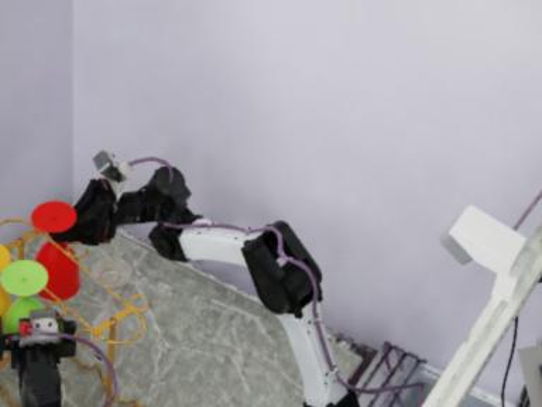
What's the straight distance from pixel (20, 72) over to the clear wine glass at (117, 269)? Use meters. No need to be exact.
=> Roughly 0.4 m
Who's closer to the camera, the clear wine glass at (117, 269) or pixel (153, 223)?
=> The clear wine glass at (117, 269)
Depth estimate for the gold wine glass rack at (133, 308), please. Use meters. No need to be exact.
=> Roughly 2.3 m
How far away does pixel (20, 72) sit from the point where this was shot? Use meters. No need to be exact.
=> Roughly 2.5 m
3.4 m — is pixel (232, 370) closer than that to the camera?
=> Yes
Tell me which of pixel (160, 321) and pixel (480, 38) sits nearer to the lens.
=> Pixel (480, 38)
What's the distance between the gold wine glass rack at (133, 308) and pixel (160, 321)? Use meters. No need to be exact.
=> Roughly 0.4 m
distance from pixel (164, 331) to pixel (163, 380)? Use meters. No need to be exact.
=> Roughly 0.1 m
